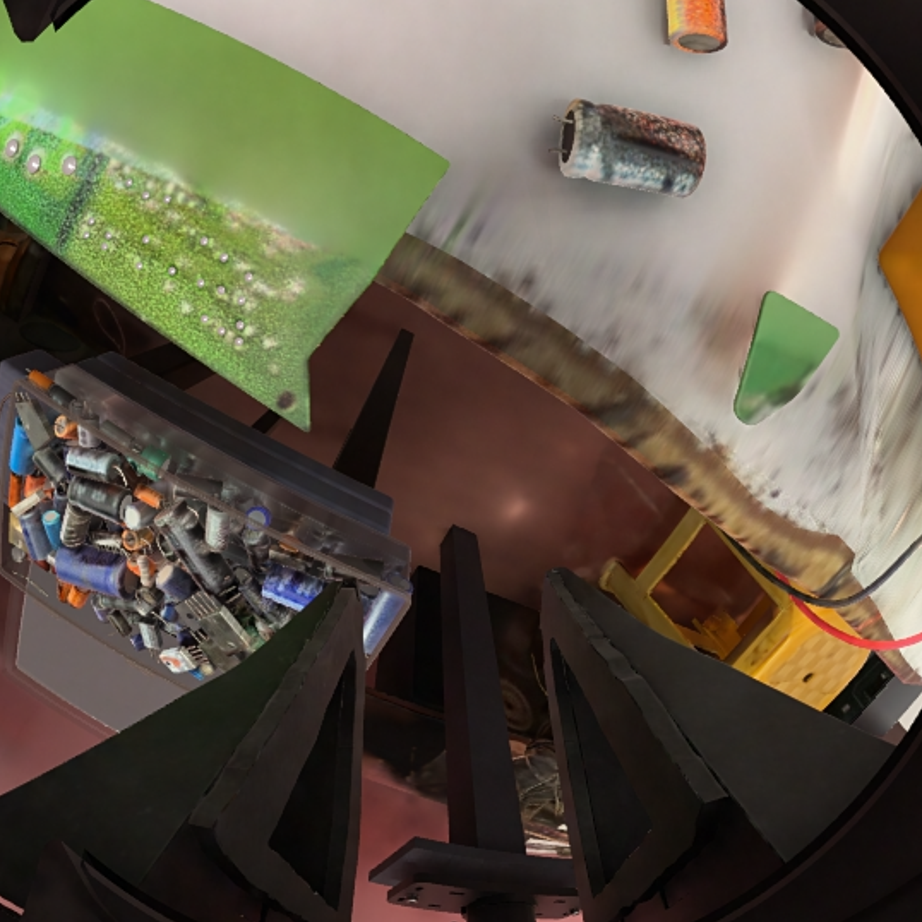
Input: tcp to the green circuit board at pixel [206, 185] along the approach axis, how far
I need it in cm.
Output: 3.4 cm
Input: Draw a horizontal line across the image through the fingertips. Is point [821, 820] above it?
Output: no
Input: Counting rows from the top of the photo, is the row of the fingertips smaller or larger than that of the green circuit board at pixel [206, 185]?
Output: larger
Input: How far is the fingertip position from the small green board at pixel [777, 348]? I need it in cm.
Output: 9.6 cm
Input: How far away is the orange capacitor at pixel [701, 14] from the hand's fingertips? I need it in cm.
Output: 13.3 cm
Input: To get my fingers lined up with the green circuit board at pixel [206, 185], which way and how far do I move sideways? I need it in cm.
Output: 5.1 cm left
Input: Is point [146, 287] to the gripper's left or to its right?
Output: left
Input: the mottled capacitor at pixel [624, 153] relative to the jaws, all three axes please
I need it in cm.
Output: 3.3 cm right, 8.3 cm up and 2.2 cm forward
